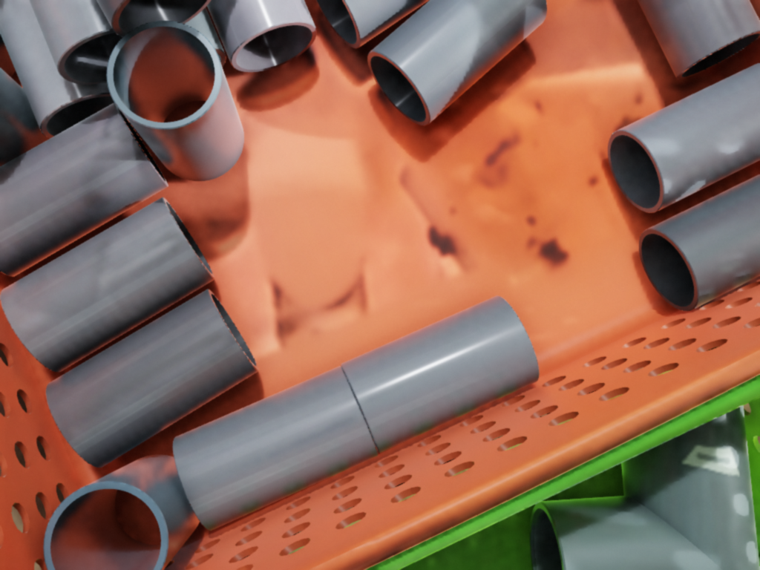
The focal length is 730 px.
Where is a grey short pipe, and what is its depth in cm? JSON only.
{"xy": [208, 148], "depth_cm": 22.2}
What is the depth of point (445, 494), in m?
0.17
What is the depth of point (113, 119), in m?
0.22
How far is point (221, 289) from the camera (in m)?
0.25
